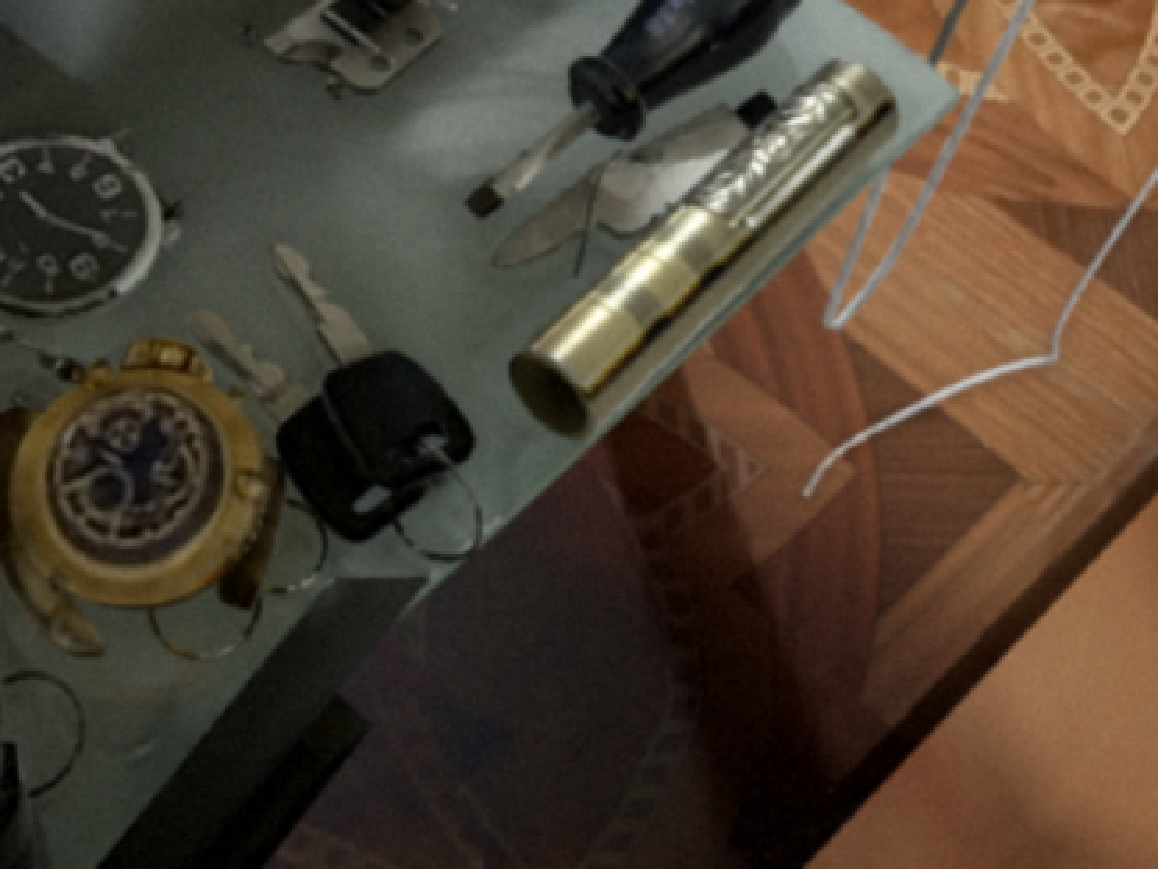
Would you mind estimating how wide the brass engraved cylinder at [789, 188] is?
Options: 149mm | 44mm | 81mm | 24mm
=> 24mm
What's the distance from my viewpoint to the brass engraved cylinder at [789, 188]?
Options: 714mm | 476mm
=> 476mm
